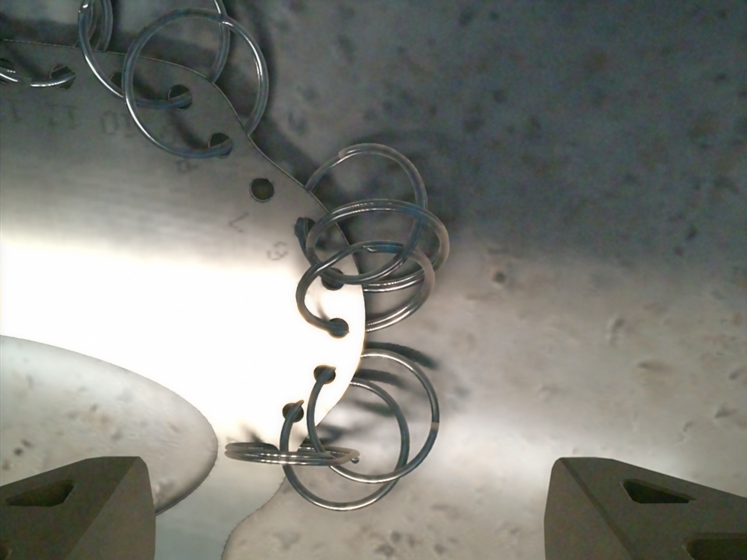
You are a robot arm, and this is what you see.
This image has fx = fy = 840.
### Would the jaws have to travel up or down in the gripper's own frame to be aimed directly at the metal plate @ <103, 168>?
up

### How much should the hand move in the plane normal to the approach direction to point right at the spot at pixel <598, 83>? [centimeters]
3.9 centimeters right, then 3.0 centimeters up

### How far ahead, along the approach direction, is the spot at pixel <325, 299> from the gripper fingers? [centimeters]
about 5.0 centimeters

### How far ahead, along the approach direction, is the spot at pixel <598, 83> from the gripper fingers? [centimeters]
about 5.8 centimeters

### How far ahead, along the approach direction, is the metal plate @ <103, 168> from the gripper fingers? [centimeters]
about 5.7 centimeters

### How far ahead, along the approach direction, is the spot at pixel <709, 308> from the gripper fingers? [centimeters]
about 4.8 centimeters

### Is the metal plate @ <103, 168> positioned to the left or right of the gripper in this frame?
left

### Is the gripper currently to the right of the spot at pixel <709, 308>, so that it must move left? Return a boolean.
false

